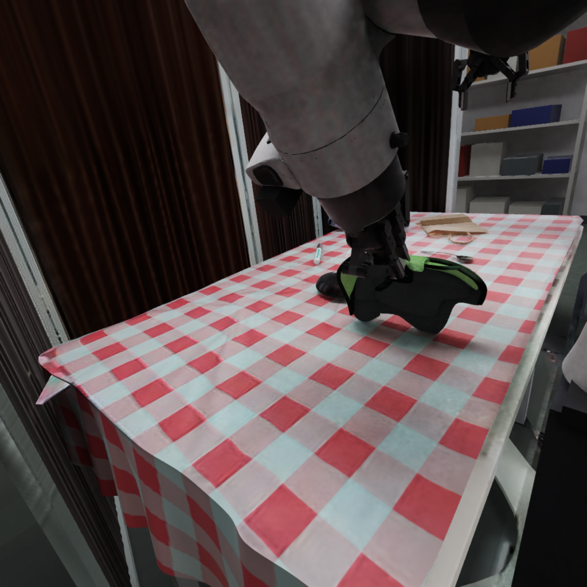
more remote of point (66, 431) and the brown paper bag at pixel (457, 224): The brown paper bag at pixel (457, 224).
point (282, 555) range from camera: 9.6 inches.
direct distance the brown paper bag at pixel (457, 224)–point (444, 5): 37.7 inches.
